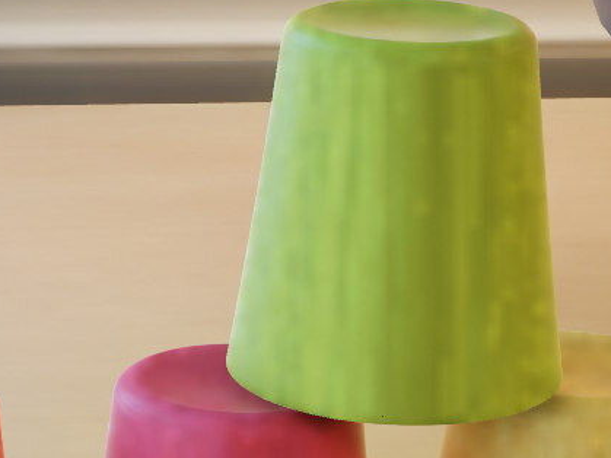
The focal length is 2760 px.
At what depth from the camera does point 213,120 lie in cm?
118.9

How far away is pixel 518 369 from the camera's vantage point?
59.8 centimetres

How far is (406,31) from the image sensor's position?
59.5 cm

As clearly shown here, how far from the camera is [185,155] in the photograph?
1.129 m

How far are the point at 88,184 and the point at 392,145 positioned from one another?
510mm

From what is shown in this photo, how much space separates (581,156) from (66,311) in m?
0.304

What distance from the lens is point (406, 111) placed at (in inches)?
22.81

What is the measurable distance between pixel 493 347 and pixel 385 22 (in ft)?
0.245

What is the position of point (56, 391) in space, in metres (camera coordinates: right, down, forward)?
(-0.076, 0.050, 0.846)

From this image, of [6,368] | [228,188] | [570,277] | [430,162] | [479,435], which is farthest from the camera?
[228,188]

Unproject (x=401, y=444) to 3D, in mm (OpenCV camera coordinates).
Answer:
(28, 63, 813)

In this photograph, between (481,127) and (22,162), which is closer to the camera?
(481,127)

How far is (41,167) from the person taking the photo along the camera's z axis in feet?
3.620

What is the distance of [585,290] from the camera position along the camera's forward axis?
0.968 meters

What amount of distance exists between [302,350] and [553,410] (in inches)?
2.34

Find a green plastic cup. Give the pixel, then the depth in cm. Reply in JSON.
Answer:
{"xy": [416, 317], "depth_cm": 58.6}

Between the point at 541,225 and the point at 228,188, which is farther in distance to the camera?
the point at 228,188

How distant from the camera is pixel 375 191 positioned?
22.95 inches
